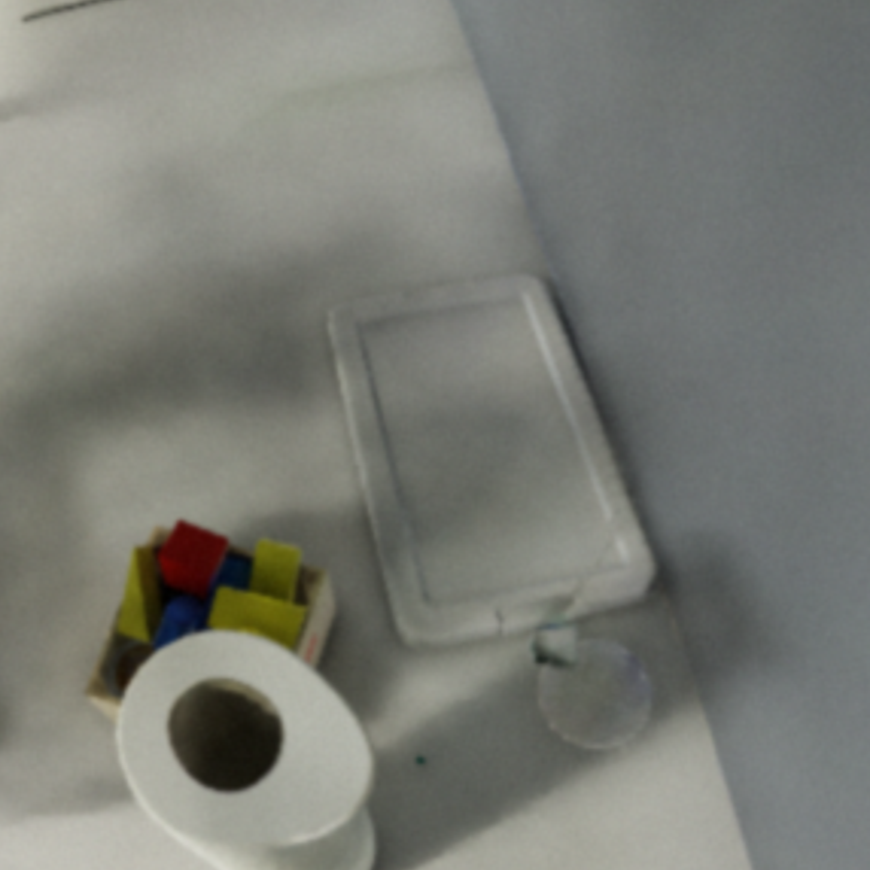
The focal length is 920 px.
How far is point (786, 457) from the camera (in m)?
0.471
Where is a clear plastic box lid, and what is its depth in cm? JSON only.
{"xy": [436, 418], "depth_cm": 73.9}
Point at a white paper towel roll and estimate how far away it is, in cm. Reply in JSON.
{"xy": [278, 789], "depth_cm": 33.0}
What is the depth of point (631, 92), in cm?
57.1
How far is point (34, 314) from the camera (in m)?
0.766
